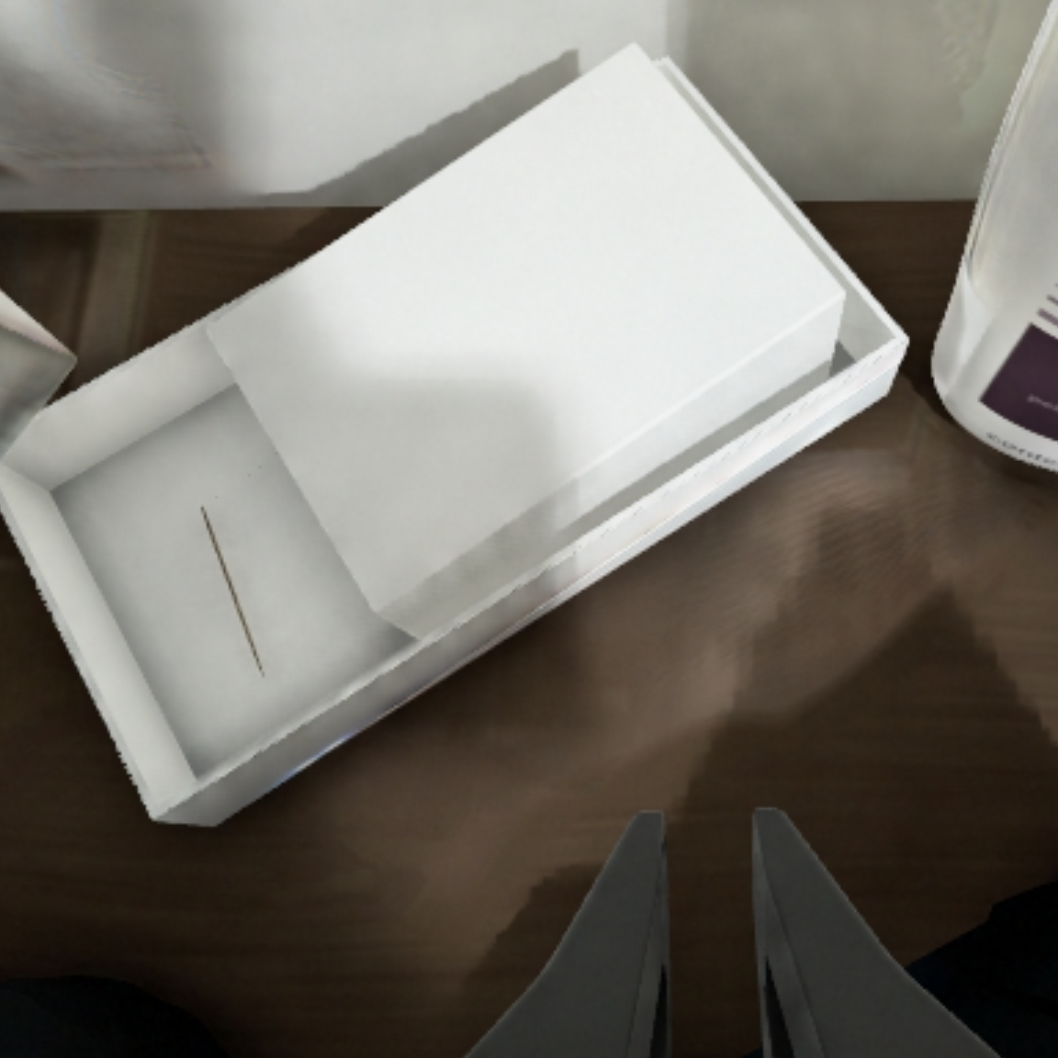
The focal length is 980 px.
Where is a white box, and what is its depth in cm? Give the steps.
Pixel: (384, 491)
Opposite edges: (71, 654), (785, 195)
Span in pixels = sqrt((785 - 71)^2 + (654 - 195)^2) = 849 px
Actual span: about 16.5 cm
Distance = focal length * actual span / span in pixels = 980 * 16.5 / 849 = 19.0 cm
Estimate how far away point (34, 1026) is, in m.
0.159
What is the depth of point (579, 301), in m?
0.186
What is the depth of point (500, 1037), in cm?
6.5
